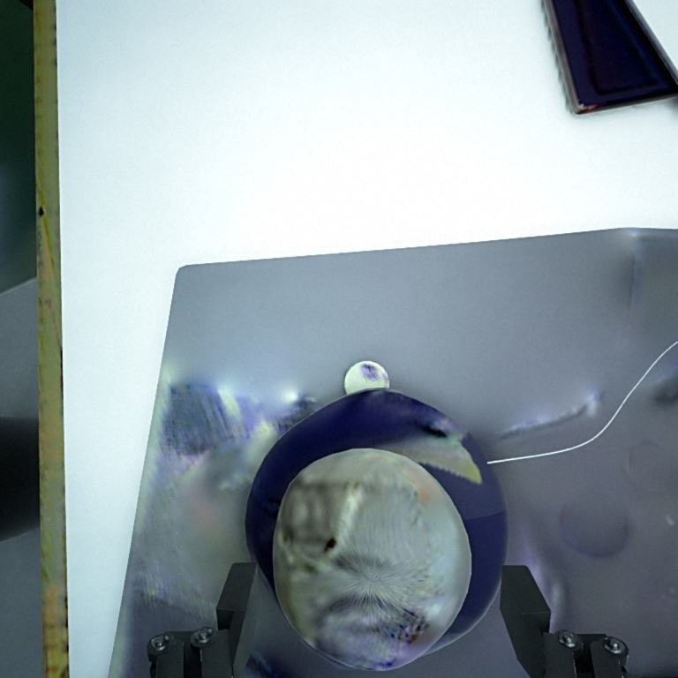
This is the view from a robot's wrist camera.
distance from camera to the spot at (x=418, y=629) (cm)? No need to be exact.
19
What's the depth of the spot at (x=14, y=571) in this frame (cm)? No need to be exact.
70
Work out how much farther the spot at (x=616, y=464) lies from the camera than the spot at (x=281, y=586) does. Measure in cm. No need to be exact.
6
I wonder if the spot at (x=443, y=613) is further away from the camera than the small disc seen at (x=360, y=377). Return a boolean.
false
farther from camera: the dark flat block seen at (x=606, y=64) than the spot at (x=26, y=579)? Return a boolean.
false
